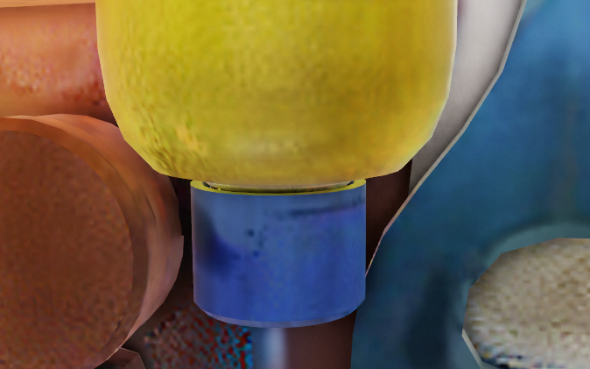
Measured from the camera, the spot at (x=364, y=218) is 14 centimetres away.
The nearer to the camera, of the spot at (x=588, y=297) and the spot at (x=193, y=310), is the spot at (x=588, y=297).
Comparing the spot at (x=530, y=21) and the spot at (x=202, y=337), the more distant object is the spot at (x=202, y=337).
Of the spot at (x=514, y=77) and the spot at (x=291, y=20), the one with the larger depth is the spot at (x=514, y=77).
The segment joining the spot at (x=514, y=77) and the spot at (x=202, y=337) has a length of 8 centimetres.
